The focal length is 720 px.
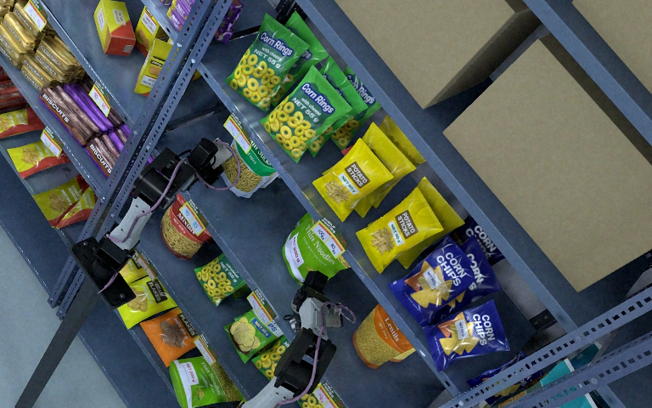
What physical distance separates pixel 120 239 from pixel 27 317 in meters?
1.369

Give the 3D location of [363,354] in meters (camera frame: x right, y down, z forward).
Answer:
(0.109, 0.433, 2.071)

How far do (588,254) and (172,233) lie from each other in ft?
4.554

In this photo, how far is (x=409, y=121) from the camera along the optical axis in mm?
1519

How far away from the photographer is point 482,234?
1.794 m

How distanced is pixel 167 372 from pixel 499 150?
5.325ft

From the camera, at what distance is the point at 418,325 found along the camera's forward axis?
1.751 m

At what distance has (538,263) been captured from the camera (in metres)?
1.479

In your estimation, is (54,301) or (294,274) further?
(54,301)

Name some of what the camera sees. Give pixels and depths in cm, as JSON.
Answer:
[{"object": "yellow red packet", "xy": [48, 202], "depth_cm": 268.9}, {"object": "yellow crisp packet", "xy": [345, 175], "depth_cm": 174.0}, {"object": "red yellow snack box", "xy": [117, 19], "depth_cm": 222.9}, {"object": "blue crisp packet", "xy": [463, 328], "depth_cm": 168.0}]

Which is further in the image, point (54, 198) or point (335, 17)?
point (54, 198)

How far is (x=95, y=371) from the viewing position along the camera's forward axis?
9.650ft

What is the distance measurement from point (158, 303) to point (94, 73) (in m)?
0.908

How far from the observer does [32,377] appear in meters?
2.483

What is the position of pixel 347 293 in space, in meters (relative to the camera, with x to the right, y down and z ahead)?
(0.067, 0.275, 2.203)

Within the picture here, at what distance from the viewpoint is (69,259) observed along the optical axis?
2.728 m

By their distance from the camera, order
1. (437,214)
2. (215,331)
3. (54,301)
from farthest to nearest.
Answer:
1. (54,301)
2. (215,331)
3. (437,214)

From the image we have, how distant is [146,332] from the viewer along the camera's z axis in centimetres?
261.4
